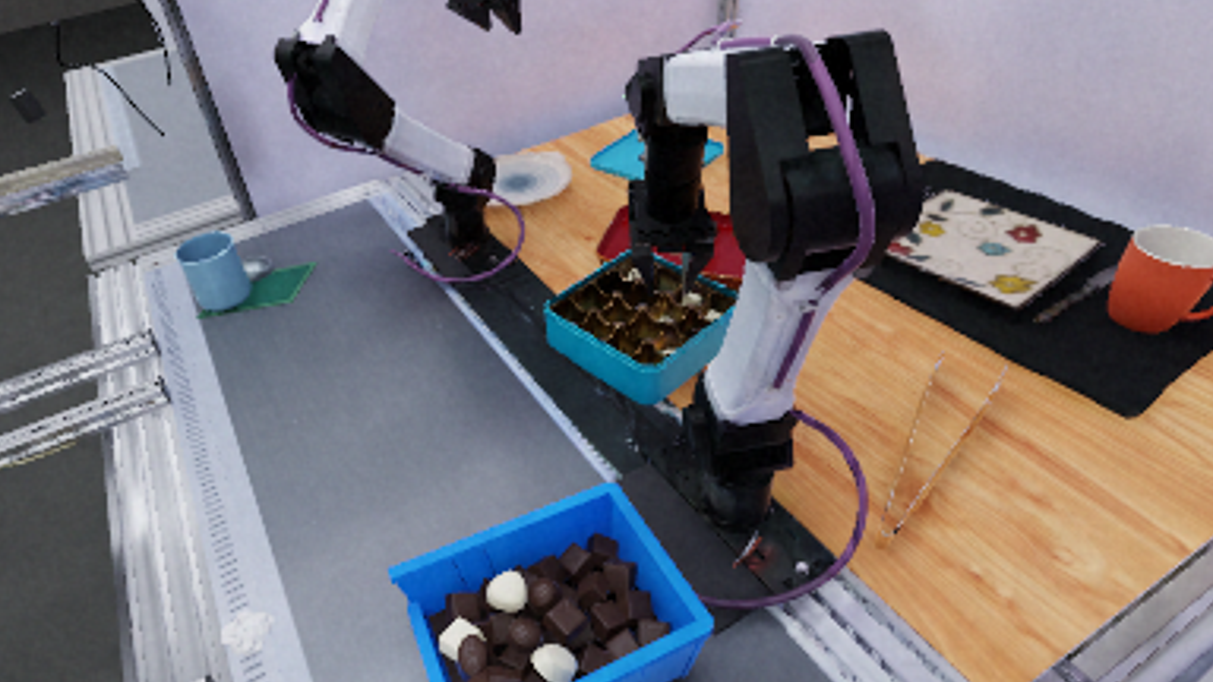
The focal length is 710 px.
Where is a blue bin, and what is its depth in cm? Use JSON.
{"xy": [478, 557], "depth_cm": 59.6}
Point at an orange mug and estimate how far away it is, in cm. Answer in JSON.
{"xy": [1164, 276], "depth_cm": 77.4}
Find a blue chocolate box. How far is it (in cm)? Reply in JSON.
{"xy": [674, 370], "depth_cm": 81.9}
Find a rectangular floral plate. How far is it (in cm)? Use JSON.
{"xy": [1034, 263], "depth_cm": 93.2}
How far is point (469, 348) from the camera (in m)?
0.938
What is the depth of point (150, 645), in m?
0.663
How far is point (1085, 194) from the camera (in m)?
1.045
